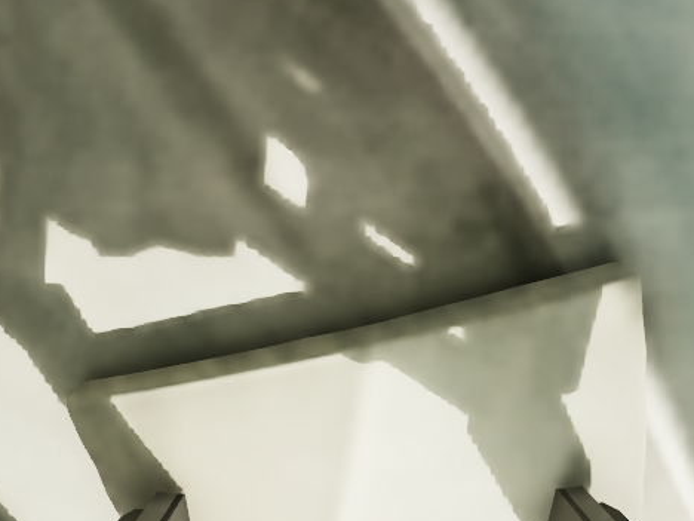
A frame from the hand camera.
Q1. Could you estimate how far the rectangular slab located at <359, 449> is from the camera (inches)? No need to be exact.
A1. Roughly 4 inches.

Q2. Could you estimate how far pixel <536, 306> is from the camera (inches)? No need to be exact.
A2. Roughly 4 inches.

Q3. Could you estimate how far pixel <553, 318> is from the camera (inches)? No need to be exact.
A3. Roughly 4 inches.

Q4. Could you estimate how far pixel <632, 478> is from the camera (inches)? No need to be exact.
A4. Roughly 5 inches.

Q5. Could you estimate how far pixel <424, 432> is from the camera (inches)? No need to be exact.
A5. Roughly 4 inches.

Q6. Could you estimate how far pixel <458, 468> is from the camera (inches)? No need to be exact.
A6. Roughly 4 inches.

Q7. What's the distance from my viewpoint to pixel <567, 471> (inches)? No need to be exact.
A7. Roughly 4 inches.

